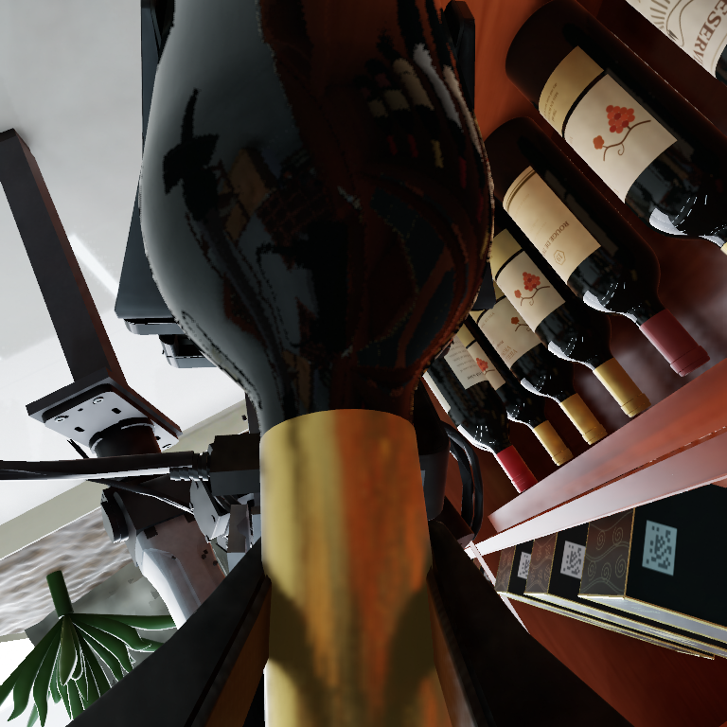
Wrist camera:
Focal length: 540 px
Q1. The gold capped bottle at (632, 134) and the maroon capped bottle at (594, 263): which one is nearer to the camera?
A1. the gold capped bottle

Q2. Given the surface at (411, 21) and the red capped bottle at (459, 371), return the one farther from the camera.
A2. the red capped bottle at (459, 371)

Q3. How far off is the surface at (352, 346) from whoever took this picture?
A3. 8.4 cm

